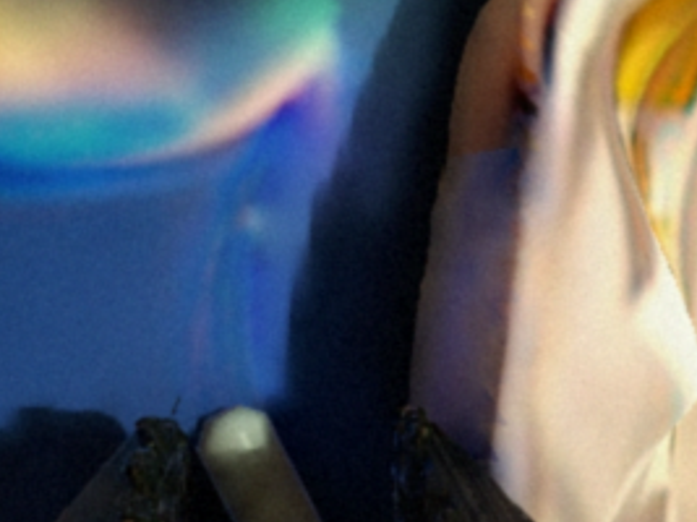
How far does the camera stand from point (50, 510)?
106 millimetres

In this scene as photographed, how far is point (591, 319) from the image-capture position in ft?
0.29

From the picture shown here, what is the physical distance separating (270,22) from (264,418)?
0.05 metres

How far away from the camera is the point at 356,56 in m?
0.12

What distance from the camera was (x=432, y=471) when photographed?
0.08 m

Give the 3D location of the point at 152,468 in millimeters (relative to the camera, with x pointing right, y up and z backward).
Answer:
(-18, -19, -82)

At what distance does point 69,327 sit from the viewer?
0.352 ft

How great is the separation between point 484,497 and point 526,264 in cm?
2.3

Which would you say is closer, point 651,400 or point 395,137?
point 651,400

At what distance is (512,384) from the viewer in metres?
0.09

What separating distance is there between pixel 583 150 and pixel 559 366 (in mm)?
22

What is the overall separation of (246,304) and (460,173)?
3.0cm

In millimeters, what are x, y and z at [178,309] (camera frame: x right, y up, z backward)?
(-21, -6, -111)

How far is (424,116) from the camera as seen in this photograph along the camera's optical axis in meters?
0.12

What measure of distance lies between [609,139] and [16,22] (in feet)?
0.22

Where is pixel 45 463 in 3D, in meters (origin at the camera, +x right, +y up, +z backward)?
(-0.036, -0.024, -0.106)

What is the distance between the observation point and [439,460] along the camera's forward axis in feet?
0.28

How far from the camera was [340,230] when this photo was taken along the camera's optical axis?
0.381 ft

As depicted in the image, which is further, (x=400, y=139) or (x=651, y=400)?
(x=400, y=139)

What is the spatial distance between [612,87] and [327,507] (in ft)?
0.20
